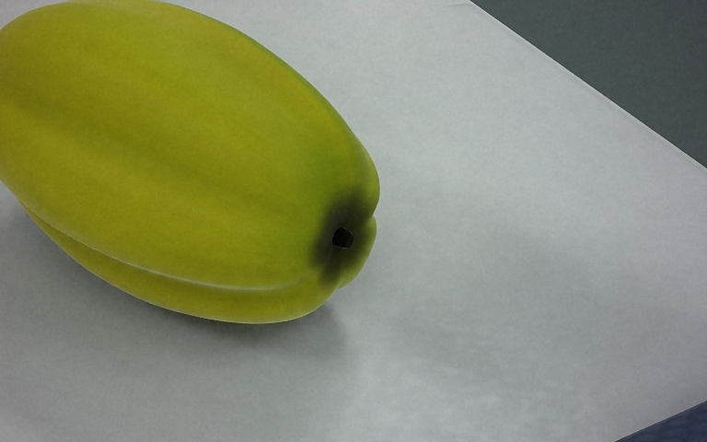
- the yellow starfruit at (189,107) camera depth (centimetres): 41
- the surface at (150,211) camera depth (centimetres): 41
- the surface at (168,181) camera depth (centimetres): 41
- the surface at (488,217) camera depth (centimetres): 49
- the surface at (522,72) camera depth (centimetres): 54
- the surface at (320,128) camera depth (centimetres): 42
